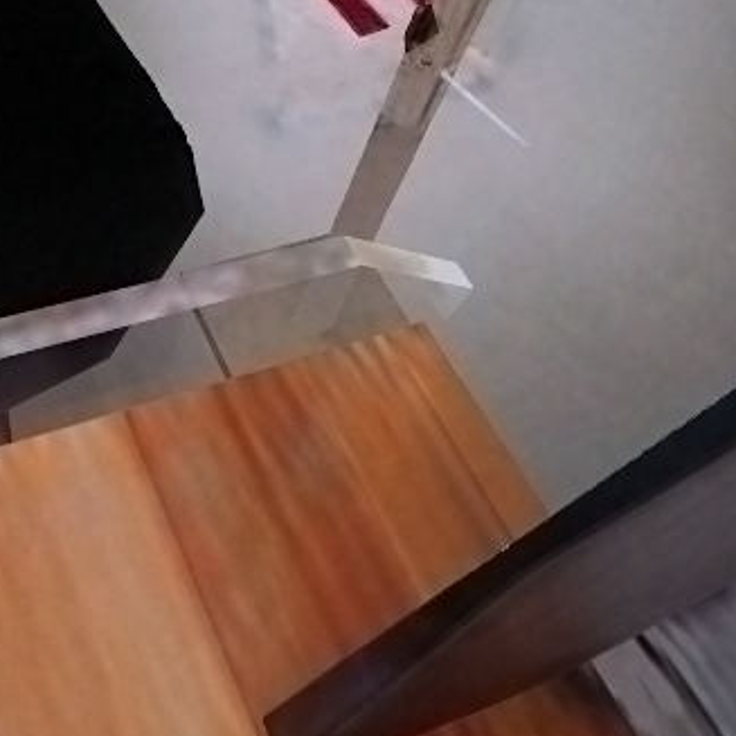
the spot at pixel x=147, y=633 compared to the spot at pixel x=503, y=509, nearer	spot at pixel x=147, y=633
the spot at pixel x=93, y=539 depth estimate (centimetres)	12
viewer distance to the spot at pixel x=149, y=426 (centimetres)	14
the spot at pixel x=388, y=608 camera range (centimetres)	13
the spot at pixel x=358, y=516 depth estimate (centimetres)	14
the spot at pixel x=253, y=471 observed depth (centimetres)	14
